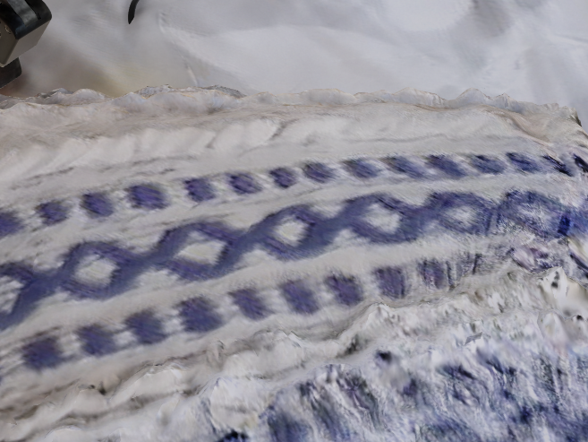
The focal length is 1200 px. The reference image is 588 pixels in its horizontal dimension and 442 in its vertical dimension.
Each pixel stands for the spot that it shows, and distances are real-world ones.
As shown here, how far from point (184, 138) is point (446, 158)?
0.428ft

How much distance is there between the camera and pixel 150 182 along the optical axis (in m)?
0.55

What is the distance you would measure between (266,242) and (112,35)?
38.6 cm

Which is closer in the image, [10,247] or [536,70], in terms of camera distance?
[10,247]

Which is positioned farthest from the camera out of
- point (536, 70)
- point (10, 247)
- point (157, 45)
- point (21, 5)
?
point (536, 70)

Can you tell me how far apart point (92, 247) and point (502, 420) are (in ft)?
0.60

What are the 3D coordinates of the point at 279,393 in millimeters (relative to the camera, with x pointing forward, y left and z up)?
(451, 5, -65)

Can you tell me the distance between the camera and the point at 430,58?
89.1 cm

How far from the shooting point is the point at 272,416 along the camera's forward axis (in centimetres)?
44.8

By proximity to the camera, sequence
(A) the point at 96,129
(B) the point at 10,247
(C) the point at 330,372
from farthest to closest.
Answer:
(A) the point at 96,129
(B) the point at 10,247
(C) the point at 330,372

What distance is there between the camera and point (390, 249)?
0.52 m

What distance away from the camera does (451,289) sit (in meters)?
0.51

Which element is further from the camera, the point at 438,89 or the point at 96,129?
the point at 438,89

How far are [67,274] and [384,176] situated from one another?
6.38 inches

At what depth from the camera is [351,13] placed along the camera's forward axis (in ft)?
3.02

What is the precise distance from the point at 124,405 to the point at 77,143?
16.3cm

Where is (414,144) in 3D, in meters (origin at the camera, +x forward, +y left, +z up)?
(0.600, -0.061, 0.038)

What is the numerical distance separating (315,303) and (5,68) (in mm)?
386

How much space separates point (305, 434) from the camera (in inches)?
17.50

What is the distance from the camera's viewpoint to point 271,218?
530 mm

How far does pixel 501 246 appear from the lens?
1.742ft

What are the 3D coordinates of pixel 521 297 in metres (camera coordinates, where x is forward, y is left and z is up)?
(0.502, -0.095, -0.032)

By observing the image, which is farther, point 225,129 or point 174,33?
point 174,33
